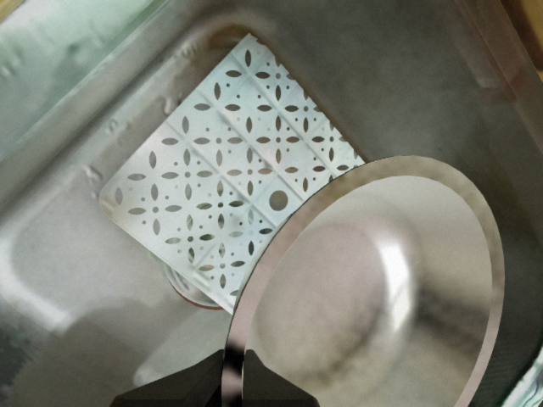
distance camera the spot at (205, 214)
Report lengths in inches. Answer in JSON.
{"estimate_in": 14.6}
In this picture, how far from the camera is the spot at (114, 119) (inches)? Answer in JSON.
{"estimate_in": 13.0}
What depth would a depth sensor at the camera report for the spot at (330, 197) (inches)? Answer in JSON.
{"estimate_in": 6.8}
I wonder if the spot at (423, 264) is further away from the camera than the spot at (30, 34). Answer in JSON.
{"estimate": true}
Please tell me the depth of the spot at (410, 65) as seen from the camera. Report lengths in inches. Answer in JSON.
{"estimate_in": 11.4}
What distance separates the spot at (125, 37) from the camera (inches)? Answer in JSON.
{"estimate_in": 6.7}
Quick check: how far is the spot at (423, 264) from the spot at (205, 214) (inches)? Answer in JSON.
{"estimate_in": 7.4}
